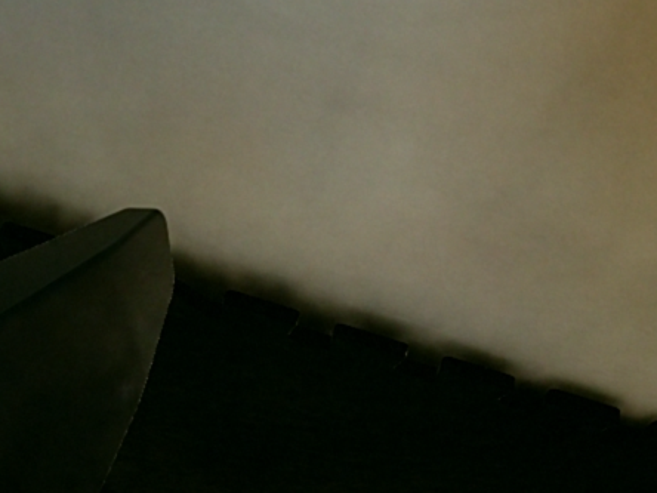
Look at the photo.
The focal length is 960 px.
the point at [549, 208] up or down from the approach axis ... down
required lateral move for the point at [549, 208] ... right
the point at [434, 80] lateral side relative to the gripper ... left
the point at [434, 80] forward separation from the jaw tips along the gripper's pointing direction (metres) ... 0.18
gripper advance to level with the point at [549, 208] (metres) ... 0.21
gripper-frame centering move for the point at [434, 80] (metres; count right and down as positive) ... -0.02, 0.04
